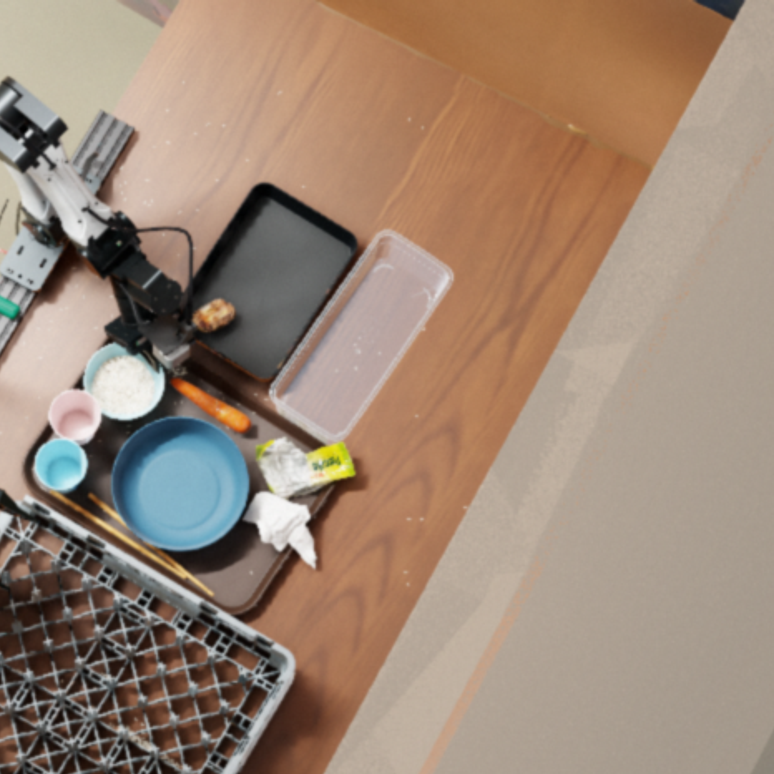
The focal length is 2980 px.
(1) how long is the clear plastic bin near (364, 356) actually, not in the image
Solution: It's about 0.33m long.
(2) What depth does the camera see the clear plastic bin near (364, 356) at?
Solution: Somewhere near 4.48m.
(3) What distance separates the black bin near (294, 254) from the pink cup near (78, 412)?
Solution: Estimated: 0.41m.
(4) From where this photo was taken, how far away is the black bin near (294, 254)?
Solution: It's 4.51m away.
